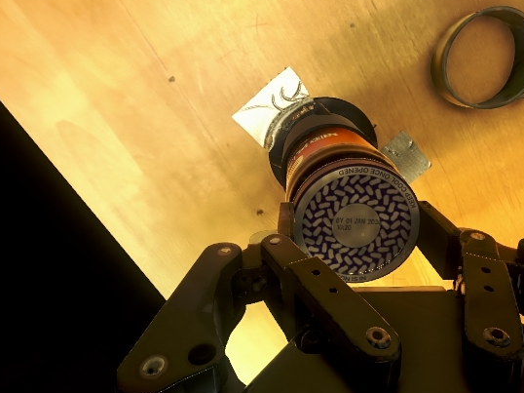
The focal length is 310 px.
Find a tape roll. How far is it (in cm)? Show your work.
Location: (523, 54)
Endpoints: (486, 8), (486, 109)
Apparent span = 109 − 8 = 101 px
True span ≈ 8.1 cm
Distance = focal length × true span / apparent span = 310 × 8.1 / 101 = 24.9 cm
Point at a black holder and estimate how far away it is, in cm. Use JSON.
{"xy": [347, 112], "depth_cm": 28.7}
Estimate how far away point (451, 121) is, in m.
0.296
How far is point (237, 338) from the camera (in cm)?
36.5
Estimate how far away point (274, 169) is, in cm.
30.6
